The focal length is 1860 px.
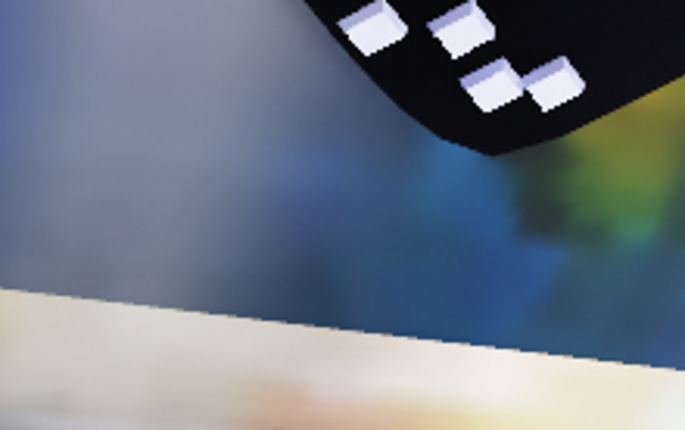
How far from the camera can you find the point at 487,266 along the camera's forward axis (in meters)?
0.173

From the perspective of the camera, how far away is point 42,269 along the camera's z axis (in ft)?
0.551

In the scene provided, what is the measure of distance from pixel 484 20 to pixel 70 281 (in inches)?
1.85

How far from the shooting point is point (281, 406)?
18.4 centimetres

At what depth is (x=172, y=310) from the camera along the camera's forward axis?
0.173 metres

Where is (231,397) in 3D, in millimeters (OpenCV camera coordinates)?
(-11, 18, 183)

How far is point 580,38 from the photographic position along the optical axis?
0.151 meters

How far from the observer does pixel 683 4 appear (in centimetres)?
14.9

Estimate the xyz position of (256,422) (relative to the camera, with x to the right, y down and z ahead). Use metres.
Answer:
(-0.008, 0.021, 0.186)

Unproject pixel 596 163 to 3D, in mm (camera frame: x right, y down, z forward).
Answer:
(23, -5, 165)

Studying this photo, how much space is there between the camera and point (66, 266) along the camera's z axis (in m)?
0.168

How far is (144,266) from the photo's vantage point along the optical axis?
0.554 ft

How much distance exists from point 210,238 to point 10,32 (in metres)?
0.029

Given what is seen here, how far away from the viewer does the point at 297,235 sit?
0.168 metres
